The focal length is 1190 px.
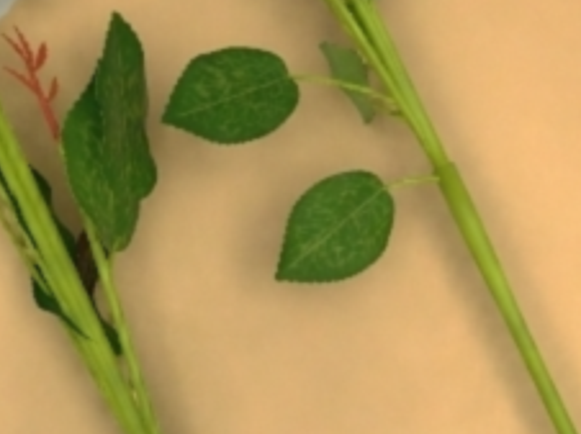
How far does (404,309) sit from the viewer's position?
296 millimetres

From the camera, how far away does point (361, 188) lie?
0.275m

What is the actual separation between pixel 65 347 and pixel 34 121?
0.196ft

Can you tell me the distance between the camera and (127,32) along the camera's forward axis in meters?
0.287

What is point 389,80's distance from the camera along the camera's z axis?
0.286 meters

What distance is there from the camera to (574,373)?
0.293 m

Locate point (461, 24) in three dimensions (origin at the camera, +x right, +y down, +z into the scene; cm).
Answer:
(4.4, -4.9, 31.6)

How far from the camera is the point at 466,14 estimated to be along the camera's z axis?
317 mm

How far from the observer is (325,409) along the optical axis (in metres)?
0.289

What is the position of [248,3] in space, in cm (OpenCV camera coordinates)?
(-1.1, -5.5, 31.6)

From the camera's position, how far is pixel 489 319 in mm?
296

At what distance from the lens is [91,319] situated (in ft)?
0.908

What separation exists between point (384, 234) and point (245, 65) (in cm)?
5.0

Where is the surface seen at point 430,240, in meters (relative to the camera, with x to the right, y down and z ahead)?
(0.035, 0.006, 0.301)
